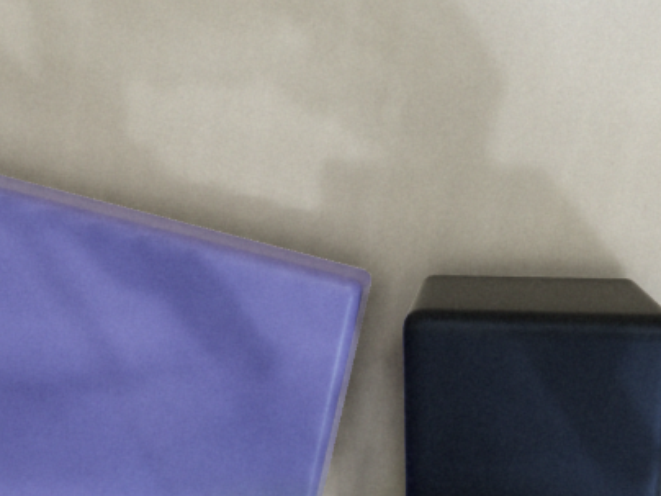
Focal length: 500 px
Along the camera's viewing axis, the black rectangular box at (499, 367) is 4.9 inches out.
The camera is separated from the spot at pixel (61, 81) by 7.8 inches.
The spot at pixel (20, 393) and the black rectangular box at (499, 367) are 6.1 inches apart.
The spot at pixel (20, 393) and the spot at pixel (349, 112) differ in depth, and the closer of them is the spot at pixel (349, 112).
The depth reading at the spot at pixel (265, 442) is 6.9 inches.
